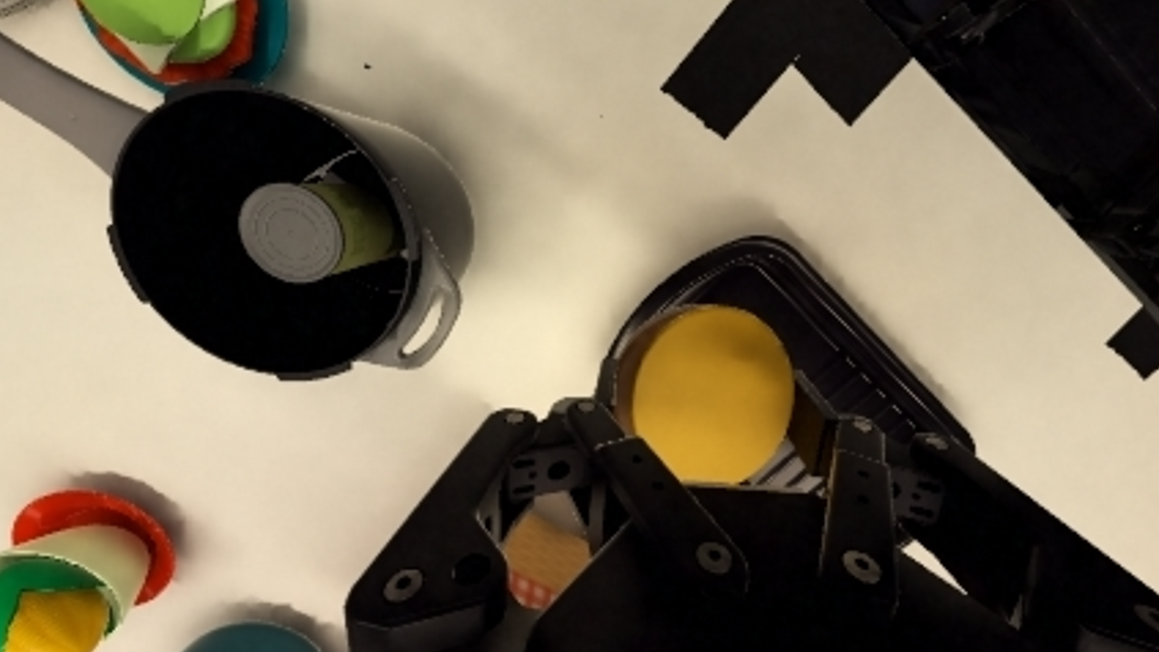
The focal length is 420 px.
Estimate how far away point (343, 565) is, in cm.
30.6
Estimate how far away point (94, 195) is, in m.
0.24
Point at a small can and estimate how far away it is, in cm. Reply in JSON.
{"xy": [310, 212], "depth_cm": 18.0}
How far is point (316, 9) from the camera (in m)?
0.22
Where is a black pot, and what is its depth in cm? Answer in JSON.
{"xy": [204, 182], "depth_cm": 18.6}
